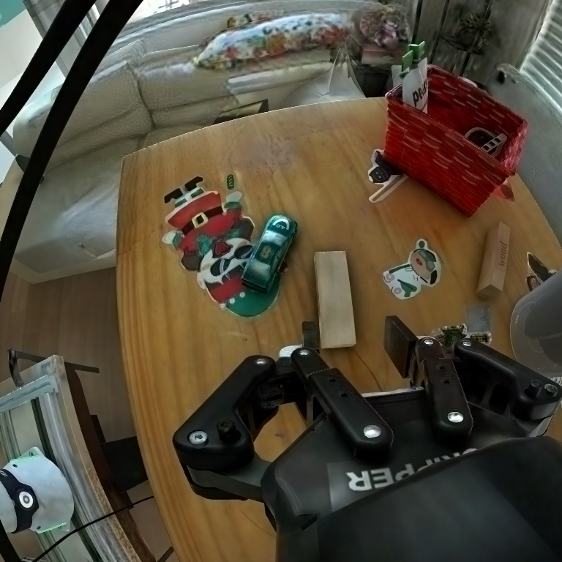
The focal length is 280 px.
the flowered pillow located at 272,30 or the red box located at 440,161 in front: The red box
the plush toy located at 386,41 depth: 99.7 centimeters
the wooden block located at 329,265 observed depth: 22.3 centimeters
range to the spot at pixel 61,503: 29.3 centimeters
